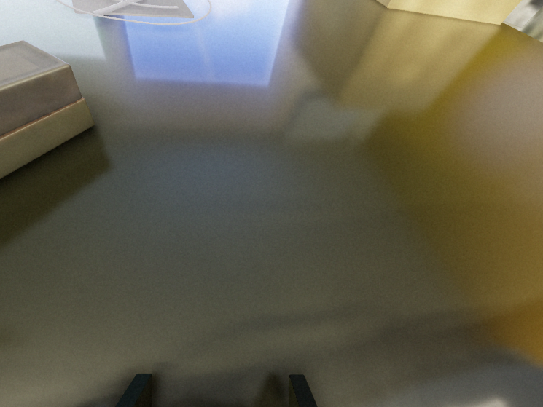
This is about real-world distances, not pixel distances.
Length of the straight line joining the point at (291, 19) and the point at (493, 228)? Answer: 44.2 cm
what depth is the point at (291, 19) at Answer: 43.0 cm
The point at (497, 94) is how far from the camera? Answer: 41.9 cm
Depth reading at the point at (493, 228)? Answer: 23.0 cm
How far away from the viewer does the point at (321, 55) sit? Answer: 36.2 cm
